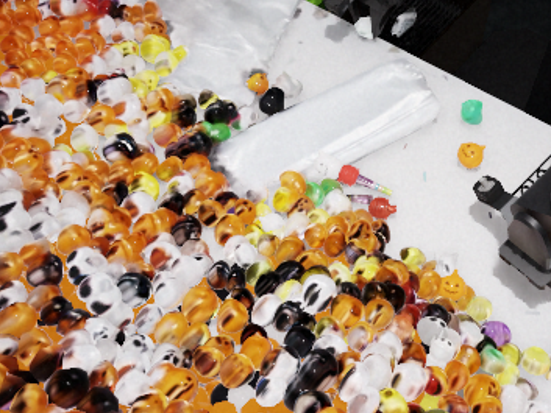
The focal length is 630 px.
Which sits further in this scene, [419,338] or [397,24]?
[397,24]

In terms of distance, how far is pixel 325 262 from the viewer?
2.506ft

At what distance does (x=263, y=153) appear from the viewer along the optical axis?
89.0cm

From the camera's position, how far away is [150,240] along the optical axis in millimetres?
826

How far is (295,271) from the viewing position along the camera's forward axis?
0.753 meters

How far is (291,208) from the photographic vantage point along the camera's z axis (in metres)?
0.829

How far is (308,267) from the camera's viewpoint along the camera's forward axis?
0.763 meters

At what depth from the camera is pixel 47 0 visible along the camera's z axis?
1069 mm

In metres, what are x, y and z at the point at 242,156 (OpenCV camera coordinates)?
(-0.045, -0.069, 0.888)

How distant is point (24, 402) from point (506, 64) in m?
1.348

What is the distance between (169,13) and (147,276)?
0.474 meters

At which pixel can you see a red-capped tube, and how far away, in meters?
(376, 208), 0.825 meters

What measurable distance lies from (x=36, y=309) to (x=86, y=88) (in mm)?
328

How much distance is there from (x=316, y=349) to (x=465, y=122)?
42.2 cm

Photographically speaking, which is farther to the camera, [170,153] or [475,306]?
[170,153]

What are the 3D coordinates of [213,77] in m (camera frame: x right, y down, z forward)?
(-0.093, -0.195, 0.966)

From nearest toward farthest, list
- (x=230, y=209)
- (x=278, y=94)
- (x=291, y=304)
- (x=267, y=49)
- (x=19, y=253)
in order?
(x=291, y=304)
(x=19, y=253)
(x=230, y=209)
(x=278, y=94)
(x=267, y=49)

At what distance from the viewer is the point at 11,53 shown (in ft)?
3.272
